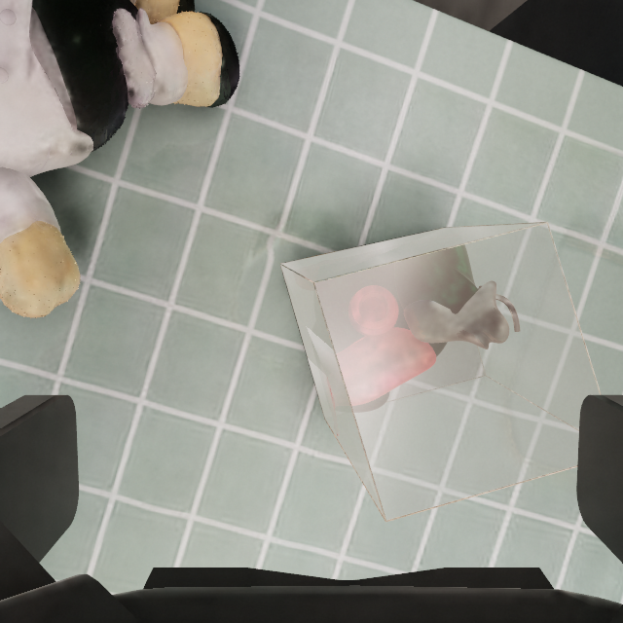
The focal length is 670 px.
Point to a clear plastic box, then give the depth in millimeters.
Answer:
(401, 338), 211 millimeters

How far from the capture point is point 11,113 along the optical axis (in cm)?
23.5

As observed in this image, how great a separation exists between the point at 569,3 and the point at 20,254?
0.465 m

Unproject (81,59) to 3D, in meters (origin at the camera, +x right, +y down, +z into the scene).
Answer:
(-0.081, -0.088, 0.233)

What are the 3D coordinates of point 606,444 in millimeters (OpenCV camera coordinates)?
(46, 20, 103)

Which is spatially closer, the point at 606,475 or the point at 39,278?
the point at 606,475

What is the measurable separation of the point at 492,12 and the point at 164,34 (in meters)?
0.930

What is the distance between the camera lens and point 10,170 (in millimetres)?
254

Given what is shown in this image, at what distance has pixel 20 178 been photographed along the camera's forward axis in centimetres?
25.6

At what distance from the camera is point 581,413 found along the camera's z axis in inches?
4.42

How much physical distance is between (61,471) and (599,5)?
495 mm

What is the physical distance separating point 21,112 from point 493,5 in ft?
3.194

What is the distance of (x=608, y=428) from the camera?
102 mm

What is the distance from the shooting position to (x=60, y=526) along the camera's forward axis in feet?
0.348

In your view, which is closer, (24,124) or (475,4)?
(24,124)

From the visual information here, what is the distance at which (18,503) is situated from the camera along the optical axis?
0.090 metres

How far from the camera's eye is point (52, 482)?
0.336 feet

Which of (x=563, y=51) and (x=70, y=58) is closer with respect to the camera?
(x=70, y=58)
